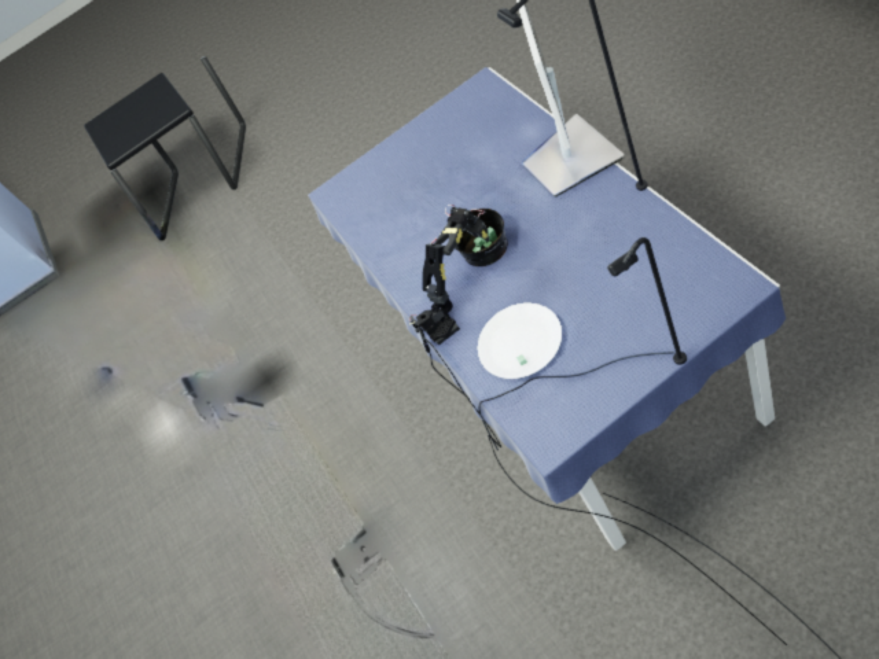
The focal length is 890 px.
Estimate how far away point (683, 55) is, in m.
4.041
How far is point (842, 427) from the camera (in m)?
2.847
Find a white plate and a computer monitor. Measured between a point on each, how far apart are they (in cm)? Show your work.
White plate: pixel (529, 330), depth ≈ 250.1 cm
Computer monitor: pixel (547, 164), depth ≈ 283.2 cm
Gap in the image plane ≈ 53.3 cm
Depth gap = 283.2 - 250.1 = 33.1 cm
Straight-line distance = √(gap in the image plane² + depth gap²) = √(53.3² + 33.1²) = 62.7 cm
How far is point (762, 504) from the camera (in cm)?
278.4
